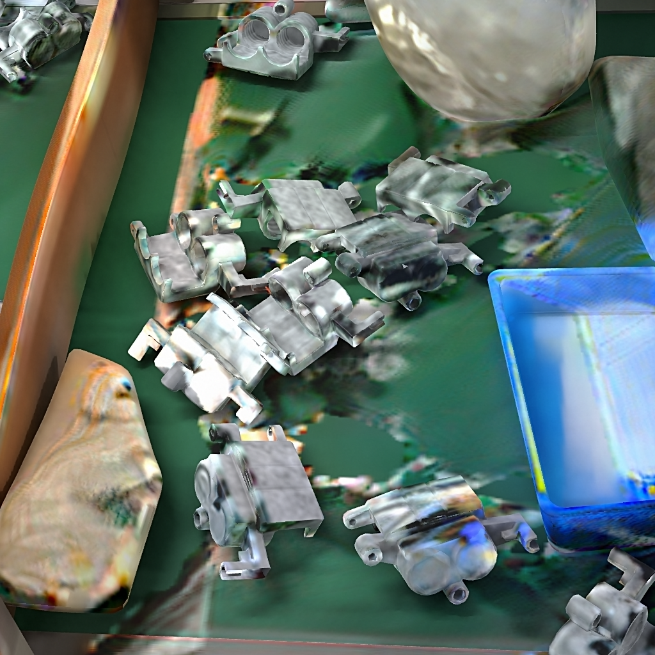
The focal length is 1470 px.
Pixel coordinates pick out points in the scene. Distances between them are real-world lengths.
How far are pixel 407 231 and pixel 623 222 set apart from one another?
0.17m

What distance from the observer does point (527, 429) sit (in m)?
0.93

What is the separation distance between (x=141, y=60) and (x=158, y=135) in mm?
71

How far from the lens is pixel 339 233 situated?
107.8 centimetres

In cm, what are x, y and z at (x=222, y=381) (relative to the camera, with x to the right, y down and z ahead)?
(-7.3, 3.7, 101.9)

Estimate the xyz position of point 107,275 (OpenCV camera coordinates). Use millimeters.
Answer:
(-170, -40, 1134)

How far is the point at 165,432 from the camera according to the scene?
1037 mm

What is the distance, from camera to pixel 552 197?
3.737 feet

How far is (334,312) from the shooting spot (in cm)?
104.7

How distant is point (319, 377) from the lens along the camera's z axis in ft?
3.46

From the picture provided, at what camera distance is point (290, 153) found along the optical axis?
1196 mm

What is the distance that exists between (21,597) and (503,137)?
542 millimetres

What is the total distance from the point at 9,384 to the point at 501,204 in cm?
41.0

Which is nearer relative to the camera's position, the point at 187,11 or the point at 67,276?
the point at 67,276

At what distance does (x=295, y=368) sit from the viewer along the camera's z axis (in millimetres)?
1048

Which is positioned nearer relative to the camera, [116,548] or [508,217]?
[116,548]

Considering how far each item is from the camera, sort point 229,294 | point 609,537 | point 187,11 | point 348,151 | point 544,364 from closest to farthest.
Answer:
point 609,537
point 544,364
point 229,294
point 348,151
point 187,11

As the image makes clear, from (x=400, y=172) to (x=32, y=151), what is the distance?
32.6 cm

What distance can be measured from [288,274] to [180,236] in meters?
0.11

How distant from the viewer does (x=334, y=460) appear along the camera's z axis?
1.01m

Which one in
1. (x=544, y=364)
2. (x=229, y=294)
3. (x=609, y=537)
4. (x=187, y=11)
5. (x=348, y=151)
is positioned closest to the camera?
(x=609, y=537)

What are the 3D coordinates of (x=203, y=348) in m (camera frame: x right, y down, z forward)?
(-0.087, 0.015, 1.035)
